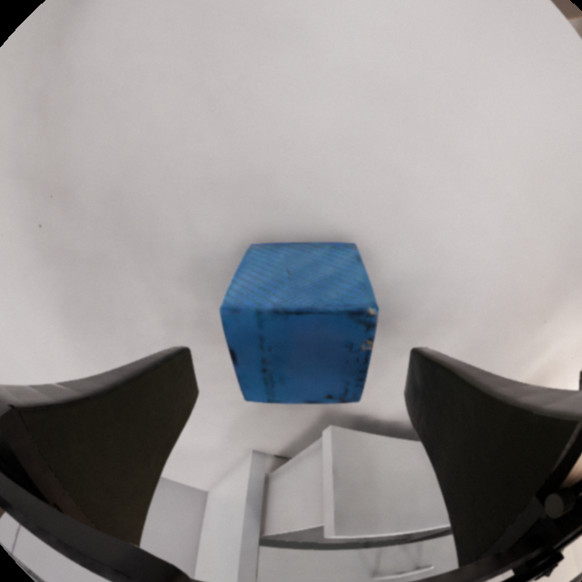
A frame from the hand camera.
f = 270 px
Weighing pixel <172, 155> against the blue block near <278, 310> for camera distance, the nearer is the blue block near <278, 310>.
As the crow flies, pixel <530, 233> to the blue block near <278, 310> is 5.6 in.
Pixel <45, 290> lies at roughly 5.9 in from the camera.
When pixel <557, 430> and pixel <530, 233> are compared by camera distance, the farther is pixel <530, 233>.
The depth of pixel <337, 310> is 3.1 in.
